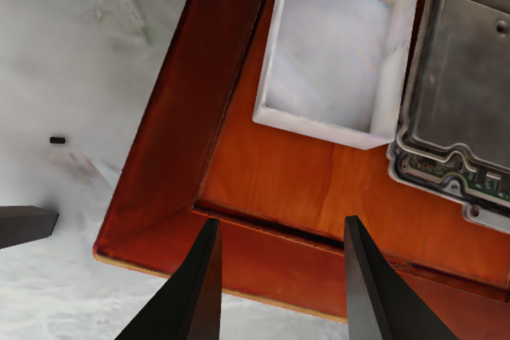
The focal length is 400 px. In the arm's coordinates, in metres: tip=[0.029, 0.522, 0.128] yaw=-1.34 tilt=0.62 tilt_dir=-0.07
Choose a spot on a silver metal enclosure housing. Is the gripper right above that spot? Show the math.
Silver metal enclosure housing: pixel (496, 221)
Where the gripper would land: (239, 222)
Offset right in the picture: about 0.214 m
Offset up in the picture: about 0.001 m
Picture right, in the arm's axes = (cos(yaw), sin(yaw)) = (cos(-1.34), sin(-1.34)) = (0.229, -0.973)
Picture up, in the arm's axes = (-sin(yaw), cos(yaw)) = (0.973, 0.229)
Move = offset right * picture right + offset up * picture up = 0.214 * (0.229, -0.973) + 0.001 * (0.973, 0.229) = (0.050, -0.208) m
Target = tip + move = (0.029, 0.522) + (0.050, -0.208) = (0.079, 0.314) m
Distance to move = sqrt(0.050^2 + (-0.208)^2) = 0.214 m
Lined up (within 0.02 m)? 0.214 >= 0.02, so no
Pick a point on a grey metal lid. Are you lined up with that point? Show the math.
Grey metal lid: pixel (484, 59)
Where the gripper would land: (239, 222)
Offset right in the picture: about 0.204 m
Offset up in the picture: about 0.139 m
Picture right, in the arm's axes = (cos(yaw), sin(yaw)) = (cos(-1.34), sin(-1.34)) = (0.229, -0.973)
Picture up, in the arm's axes = (-sin(yaw), cos(yaw)) = (0.973, 0.229)
Move = offset right * picture right + offset up * picture up = 0.204 * (0.229, -0.973) + 0.139 * (0.973, 0.229) = (0.182, -0.167) m
Target = tip + move = (0.029, 0.522) + (0.182, -0.167) = (0.211, 0.355) m
Distance to move = sqrt(0.182^2 + (-0.167)^2) = 0.247 m
Lined up (within 0.02 m)? 0.247 >= 0.02, so no
